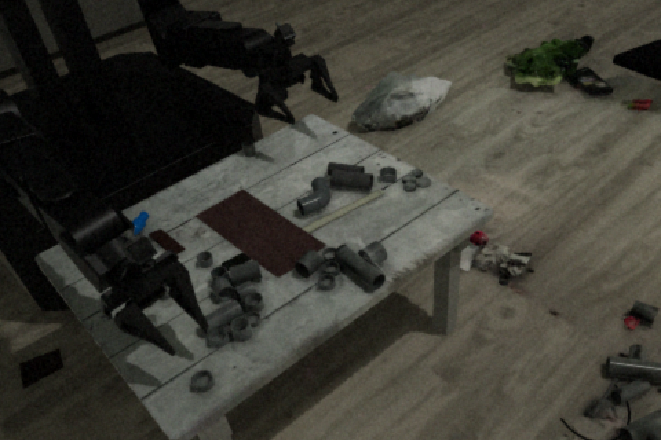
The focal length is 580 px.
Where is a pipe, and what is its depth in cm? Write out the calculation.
Pixel: (636, 388)
Opposite edges: (612, 399), (648, 383)
Size in pixels = √((648 - 612)² + (399 - 383)²) = 39 px
Real size ≈ 6.5 cm
Distance = focal length · real size / size in pixels = 580 · 6.5 / 39 = 96.7 cm
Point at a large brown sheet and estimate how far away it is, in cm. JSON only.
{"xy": [285, 246], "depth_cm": 92.4}
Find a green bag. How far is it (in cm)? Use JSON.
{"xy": [537, 65], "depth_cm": 175.3}
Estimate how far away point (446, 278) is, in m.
1.036
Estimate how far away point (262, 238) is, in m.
0.944
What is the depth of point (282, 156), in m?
1.116
